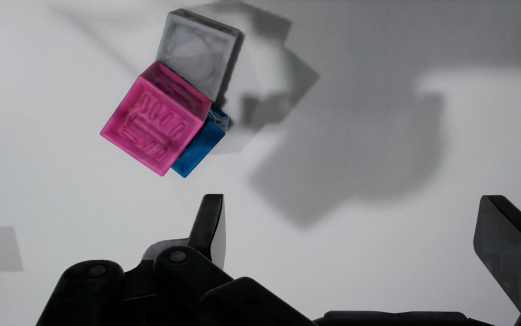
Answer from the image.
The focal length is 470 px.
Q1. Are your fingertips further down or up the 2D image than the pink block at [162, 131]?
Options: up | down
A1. down

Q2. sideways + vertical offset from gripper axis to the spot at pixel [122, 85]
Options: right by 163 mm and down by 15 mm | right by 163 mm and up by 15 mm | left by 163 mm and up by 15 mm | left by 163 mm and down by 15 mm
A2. left by 163 mm and down by 15 mm

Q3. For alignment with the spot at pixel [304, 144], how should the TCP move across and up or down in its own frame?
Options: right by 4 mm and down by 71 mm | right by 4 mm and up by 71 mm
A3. right by 4 mm and down by 71 mm

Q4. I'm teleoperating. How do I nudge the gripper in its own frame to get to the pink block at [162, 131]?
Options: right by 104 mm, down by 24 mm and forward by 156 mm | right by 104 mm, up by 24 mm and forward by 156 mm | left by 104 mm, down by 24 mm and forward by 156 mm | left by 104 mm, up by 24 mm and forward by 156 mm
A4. left by 104 mm, down by 24 mm and forward by 156 mm

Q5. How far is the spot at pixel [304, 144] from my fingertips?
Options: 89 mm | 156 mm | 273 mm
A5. 273 mm

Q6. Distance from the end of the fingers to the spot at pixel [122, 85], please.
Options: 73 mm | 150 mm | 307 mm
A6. 307 mm

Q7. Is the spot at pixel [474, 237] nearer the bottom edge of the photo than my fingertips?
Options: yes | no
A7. yes

